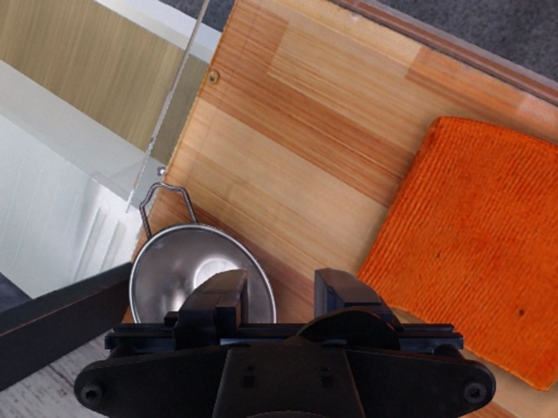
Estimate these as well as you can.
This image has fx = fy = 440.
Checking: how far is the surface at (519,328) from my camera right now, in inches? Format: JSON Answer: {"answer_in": 8.1}
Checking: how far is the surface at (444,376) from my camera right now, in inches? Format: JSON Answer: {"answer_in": 4.1}
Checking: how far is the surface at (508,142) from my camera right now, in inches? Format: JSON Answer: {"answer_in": 7.6}
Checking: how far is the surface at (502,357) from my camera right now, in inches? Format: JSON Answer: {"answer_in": 8.3}
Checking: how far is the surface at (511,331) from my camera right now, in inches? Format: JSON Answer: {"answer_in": 8.2}
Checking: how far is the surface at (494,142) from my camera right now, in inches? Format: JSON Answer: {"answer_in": 7.6}
